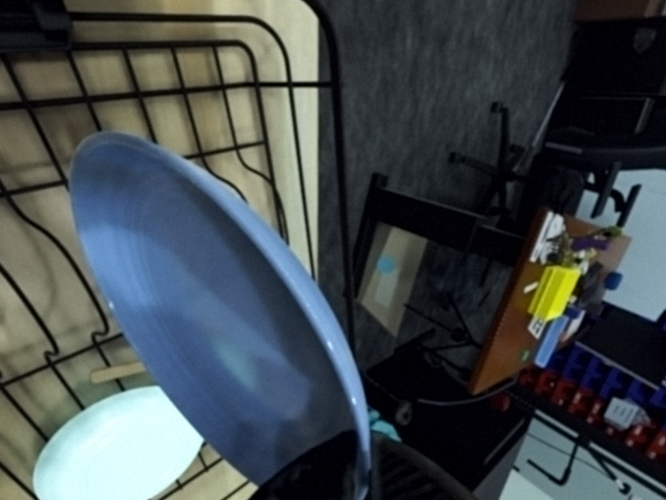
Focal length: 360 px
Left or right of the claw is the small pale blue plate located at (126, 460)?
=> left
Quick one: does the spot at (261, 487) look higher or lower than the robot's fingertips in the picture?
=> lower
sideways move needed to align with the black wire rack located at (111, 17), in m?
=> left by 0.12
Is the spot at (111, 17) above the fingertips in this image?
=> yes
